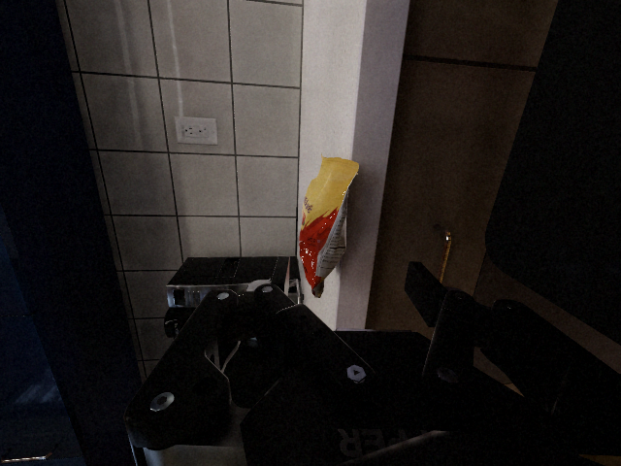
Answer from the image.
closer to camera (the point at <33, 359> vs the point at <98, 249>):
the point at <33, 359>
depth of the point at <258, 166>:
82.7 centimetres
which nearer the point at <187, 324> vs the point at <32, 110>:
the point at <187, 324>
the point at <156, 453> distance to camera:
6.1 centimetres
